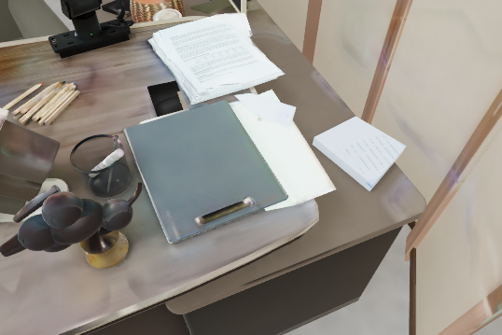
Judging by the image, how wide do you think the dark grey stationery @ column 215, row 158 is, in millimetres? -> 238 mm.
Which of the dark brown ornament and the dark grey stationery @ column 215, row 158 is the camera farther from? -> The dark grey stationery.
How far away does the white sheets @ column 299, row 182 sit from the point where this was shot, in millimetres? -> 787 mm.
